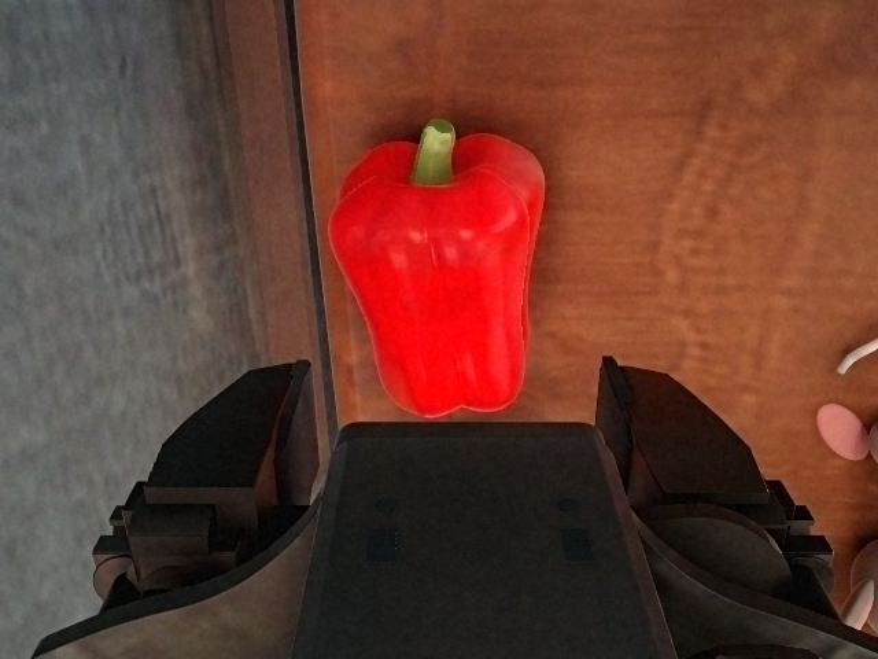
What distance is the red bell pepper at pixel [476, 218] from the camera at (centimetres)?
16.8 cm
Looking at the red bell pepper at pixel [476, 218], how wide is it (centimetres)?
4.2 cm
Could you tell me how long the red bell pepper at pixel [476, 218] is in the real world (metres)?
0.066 m
